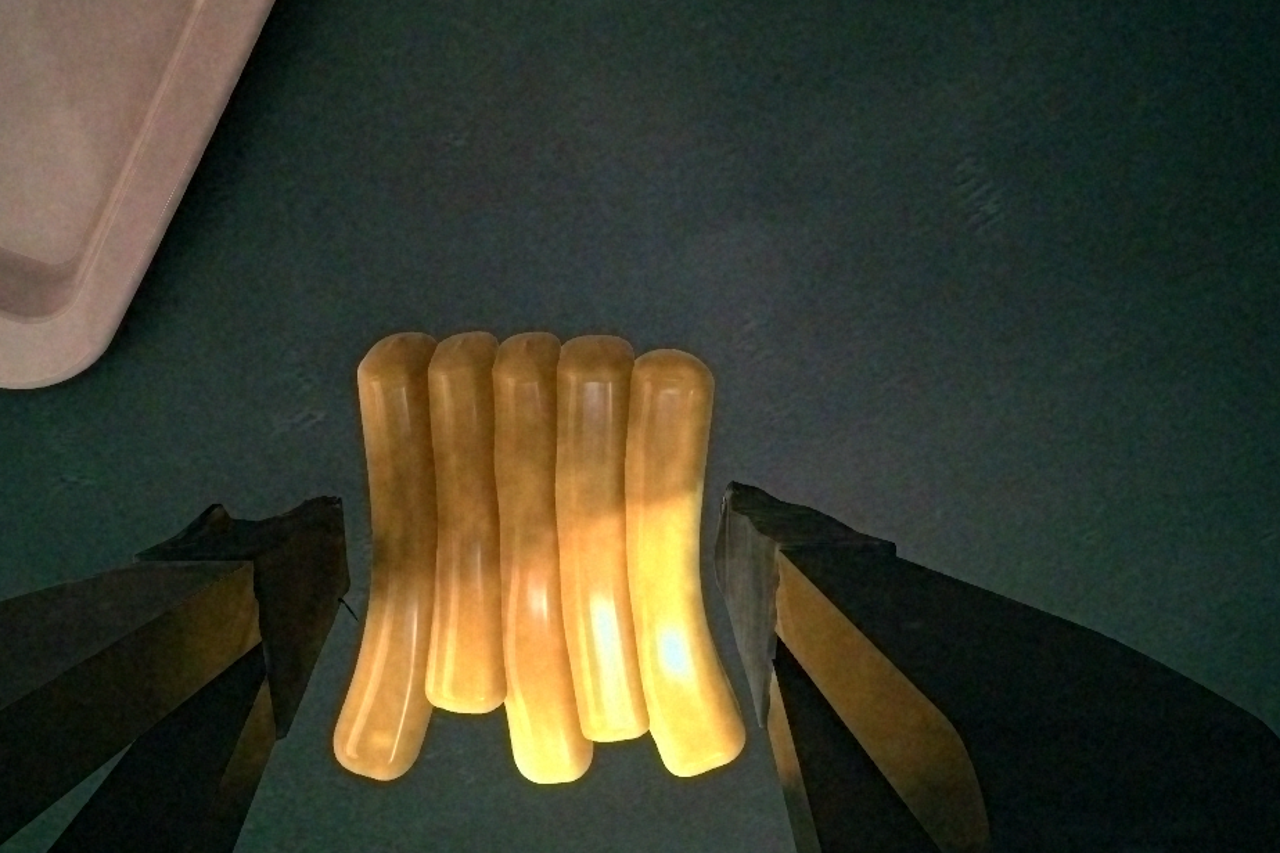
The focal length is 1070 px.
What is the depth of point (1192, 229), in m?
0.198
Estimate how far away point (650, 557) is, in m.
0.133
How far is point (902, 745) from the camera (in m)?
0.077
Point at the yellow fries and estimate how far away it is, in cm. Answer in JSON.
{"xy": [597, 522], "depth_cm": 13.1}
